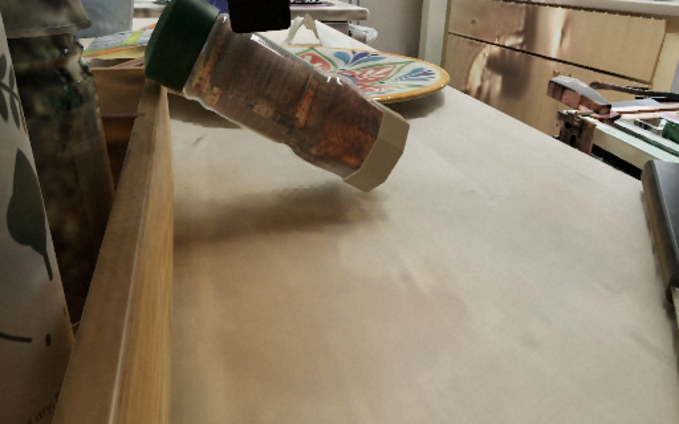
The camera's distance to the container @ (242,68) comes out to 0.222 metres.
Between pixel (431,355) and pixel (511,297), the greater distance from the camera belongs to pixel (511,297).
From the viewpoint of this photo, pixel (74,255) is 0.139 metres away.
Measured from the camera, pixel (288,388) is 0.141 metres away.
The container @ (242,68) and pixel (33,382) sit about 0.155 metres from each other.
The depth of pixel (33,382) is 0.095 metres.
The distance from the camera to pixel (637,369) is 0.151 metres.
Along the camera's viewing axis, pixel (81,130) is 0.134 metres out.
